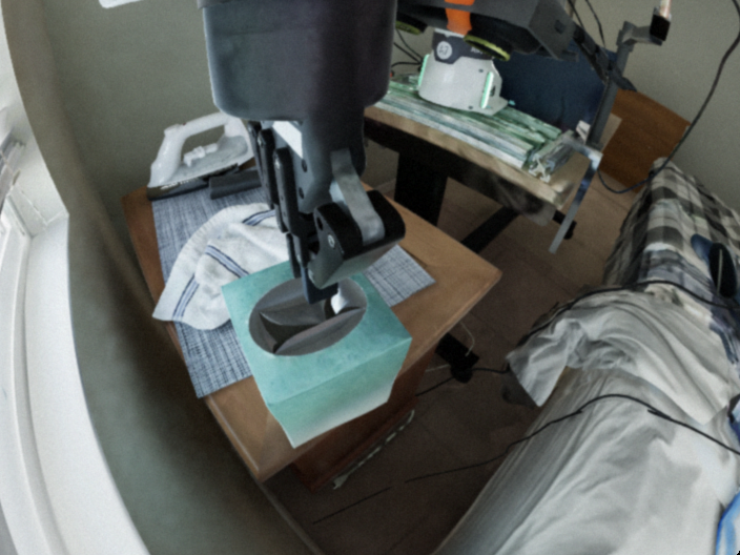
How far does the camera sit from the rumpled bed sheet seen at 682,353?
Answer: 324 millimetres.
How much distance separates the camera from the teal box seen at 307,364?
Answer: 204 millimetres.
How much greater is the camera distance to pixel 486,166 than to pixel 216,221?
Answer: 75 millimetres.
Which one is farther, camera-wise: the white clothes iron seen at 179,175 or pixel 205,471?
Answer: The white clothes iron seen at 179,175.
Quick one: depth of pixel 679,369?
Answer: 310 millimetres.
Estimate the distance that separates the teal box seen at 307,364 and the white clothes iron seen at 179,175.
Answer: 527 millimetres.
What's the range from the camera to pixel 119,78?
Answer: 553 millimetres.
What depth does the camera see pixel 245,539 at?
Answer: 292 millimetres.
